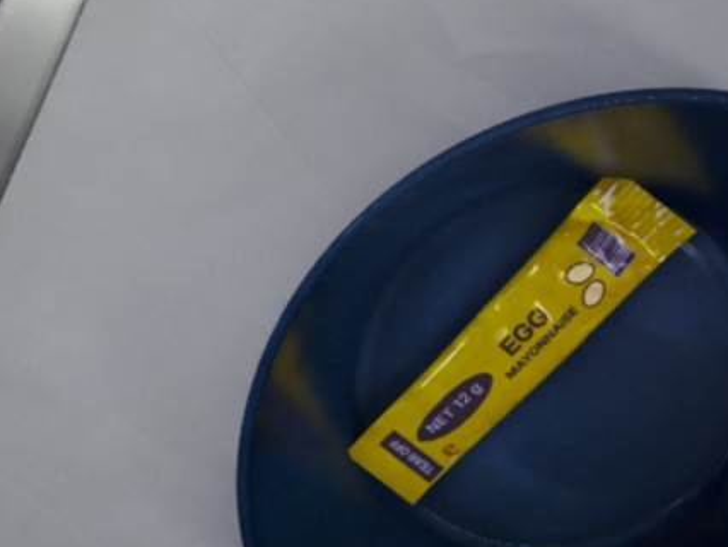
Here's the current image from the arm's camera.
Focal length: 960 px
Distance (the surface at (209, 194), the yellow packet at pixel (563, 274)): 0.097 metres
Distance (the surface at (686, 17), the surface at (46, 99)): 0.168 metres
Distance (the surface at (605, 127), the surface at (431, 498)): 0.129 metres
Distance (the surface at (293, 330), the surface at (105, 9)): 0.103 metres
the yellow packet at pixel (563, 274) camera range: 0.259 metres
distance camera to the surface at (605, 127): 0.209 metres
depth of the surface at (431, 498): 0.286 metres
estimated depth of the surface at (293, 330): 0.205 metres
